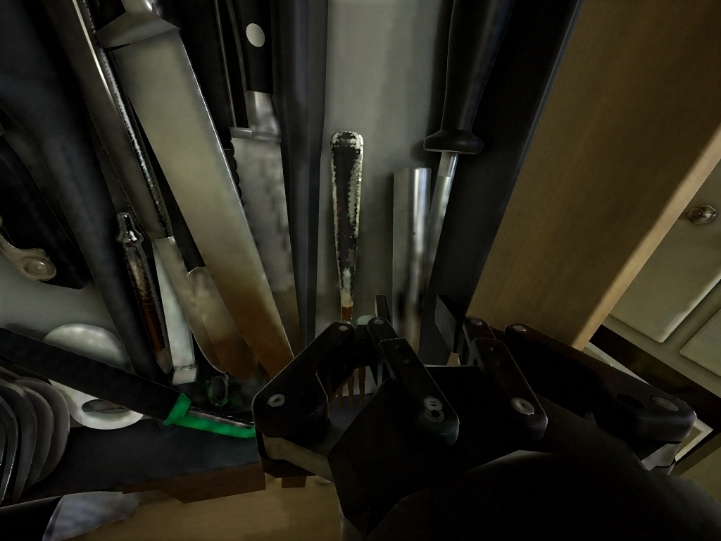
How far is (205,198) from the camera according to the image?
122 mm

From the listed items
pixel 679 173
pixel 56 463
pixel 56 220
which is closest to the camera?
pixel 679 173

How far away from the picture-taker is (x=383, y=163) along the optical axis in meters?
0.15

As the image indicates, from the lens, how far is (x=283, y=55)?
98 millimetres

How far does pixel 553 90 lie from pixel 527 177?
47 mm

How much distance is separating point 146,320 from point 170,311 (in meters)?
0.01

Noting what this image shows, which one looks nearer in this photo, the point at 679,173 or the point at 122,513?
the point at 679,173

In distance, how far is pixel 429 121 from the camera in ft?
0.47

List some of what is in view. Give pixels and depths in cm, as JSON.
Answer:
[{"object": "knife", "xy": [224, 251], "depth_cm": 13.3}, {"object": "fork", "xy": [348, 168], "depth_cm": 14.4}, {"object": "kitchen utensil", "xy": [406, 210], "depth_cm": 14.3}, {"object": "peeler", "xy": [103, 377], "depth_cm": 15.5}, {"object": "long narrow utensil", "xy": [186, 358], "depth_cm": 17.2}]

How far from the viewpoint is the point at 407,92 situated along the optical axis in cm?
13.5

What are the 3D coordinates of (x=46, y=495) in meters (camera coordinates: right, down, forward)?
(-0.219, 0.156, 0.168)

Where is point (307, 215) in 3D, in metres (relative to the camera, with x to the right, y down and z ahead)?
(-0.032, -0.033, 0.147)

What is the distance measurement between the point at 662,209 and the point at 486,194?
0.07m

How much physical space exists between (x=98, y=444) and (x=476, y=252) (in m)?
0.32

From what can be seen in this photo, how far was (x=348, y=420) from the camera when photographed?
0.23 m

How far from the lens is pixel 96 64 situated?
100 mm

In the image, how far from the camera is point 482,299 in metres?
0.18

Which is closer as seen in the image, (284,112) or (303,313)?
(284,112)
